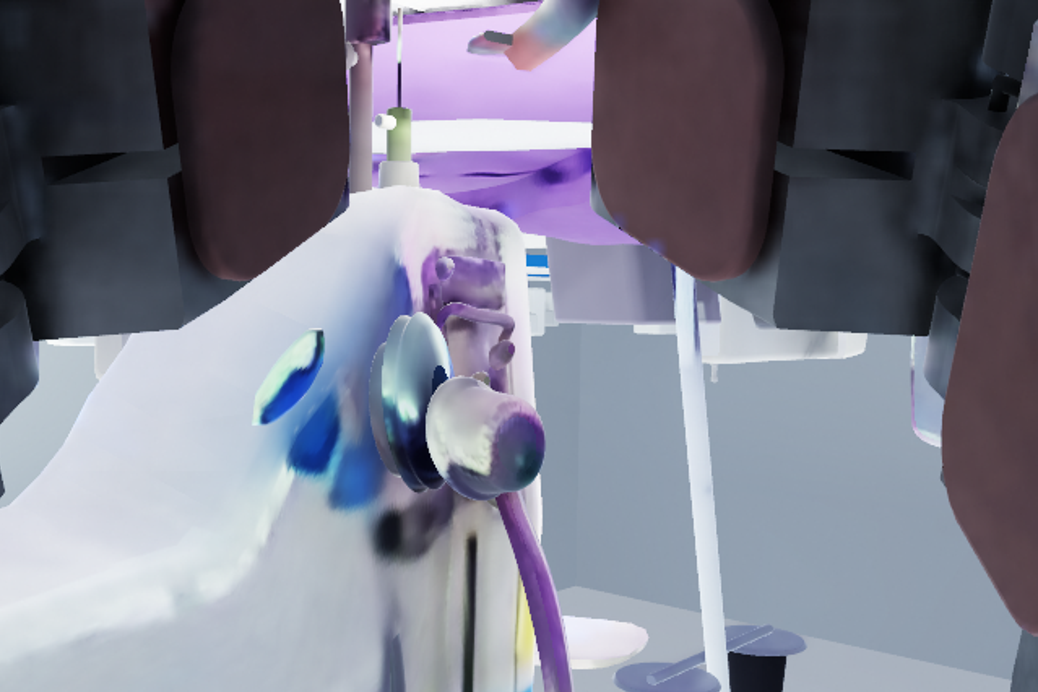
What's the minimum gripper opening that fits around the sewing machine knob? 2.7 cm
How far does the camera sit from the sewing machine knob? 23.1 cm
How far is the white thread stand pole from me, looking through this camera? 103.1 cm
